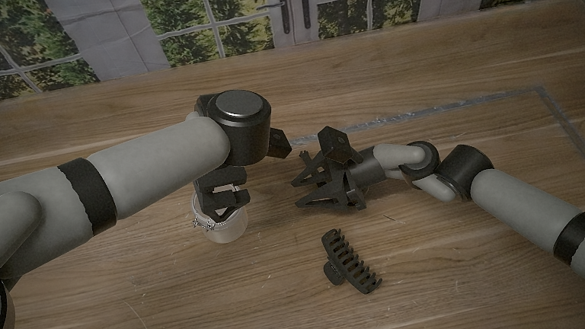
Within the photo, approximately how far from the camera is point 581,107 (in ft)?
2.765

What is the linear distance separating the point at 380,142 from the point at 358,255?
24.3 centimetres

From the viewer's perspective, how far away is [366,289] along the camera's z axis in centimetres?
64.4

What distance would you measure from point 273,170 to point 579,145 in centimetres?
55.3

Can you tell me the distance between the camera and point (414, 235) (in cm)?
71.4

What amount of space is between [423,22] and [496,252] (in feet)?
1.833

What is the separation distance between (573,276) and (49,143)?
947mm

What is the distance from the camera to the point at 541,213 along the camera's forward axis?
1.649ft

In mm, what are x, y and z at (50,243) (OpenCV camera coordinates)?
(-176, 57, 320)

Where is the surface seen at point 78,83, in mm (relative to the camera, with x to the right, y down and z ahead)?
(-463, -175, 950)

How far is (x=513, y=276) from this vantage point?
66.8cm

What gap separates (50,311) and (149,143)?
1.509 ft

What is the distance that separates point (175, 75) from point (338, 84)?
35.1 cm

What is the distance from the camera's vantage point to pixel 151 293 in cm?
68.4

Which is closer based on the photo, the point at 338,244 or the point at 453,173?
the point at 453,173

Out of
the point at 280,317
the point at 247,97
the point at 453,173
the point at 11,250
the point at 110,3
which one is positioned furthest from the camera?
the point at 110,3

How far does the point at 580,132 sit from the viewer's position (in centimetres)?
81.0

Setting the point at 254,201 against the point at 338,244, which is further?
the point at 254,201

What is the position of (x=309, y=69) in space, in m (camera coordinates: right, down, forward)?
(0.037, -0.202, 0.939)

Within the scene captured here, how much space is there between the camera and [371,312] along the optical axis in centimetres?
65.0

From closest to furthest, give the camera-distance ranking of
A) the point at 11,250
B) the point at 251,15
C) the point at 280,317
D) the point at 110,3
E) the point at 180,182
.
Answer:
the point at 11,250, the point at 180,182, the point at 280,317, the point at 110,3, the point at 251,15

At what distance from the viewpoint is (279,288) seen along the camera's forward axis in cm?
67.8

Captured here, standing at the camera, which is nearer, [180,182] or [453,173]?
[180,182]
